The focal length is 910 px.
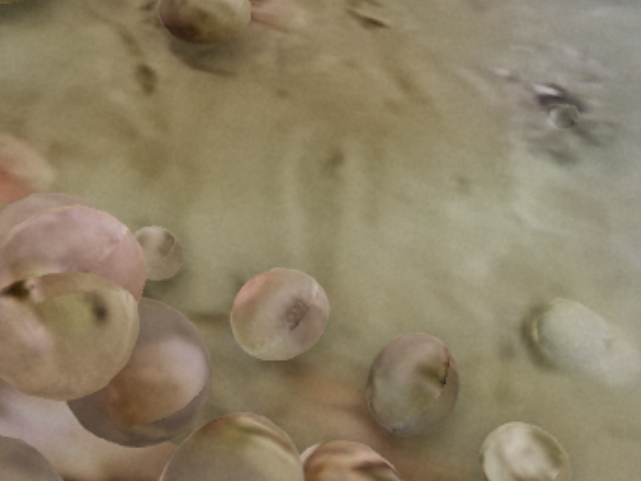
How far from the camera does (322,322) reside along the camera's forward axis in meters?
0.380

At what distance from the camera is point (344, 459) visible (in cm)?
32.3

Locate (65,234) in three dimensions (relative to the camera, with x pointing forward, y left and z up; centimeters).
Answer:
(26.0, 7.1, 0.1)

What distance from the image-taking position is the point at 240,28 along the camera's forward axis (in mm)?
503

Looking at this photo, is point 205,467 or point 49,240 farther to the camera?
point 205,467

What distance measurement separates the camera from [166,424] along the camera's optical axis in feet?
1.022

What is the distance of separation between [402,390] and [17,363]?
0.525 feet

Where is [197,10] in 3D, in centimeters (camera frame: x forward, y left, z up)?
(49.2, 6.5, 12.2)

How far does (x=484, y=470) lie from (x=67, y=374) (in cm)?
17.6

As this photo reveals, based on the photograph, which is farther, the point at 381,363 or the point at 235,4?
the point at 235,4

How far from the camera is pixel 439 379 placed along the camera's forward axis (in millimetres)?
364

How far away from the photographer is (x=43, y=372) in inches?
9.98

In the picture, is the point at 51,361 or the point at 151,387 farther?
the point at 151,387

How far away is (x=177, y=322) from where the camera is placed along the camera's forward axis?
0.328 m

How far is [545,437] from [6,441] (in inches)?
7.87

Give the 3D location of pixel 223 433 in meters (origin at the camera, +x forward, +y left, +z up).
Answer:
(0.296, 0.031, -0.063)

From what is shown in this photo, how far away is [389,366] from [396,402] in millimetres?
15

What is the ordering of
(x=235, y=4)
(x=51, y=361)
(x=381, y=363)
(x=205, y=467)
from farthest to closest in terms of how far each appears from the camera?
(x=235, y=4) → (x=381, y=363) → (x=205, y=467) → (x=51, y=361)

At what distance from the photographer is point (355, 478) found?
1.028 ft

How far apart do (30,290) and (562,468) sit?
20.9cm

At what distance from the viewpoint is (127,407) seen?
0.306 meters

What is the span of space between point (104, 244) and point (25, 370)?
41 mm

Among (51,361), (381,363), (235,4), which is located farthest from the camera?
(235,4)
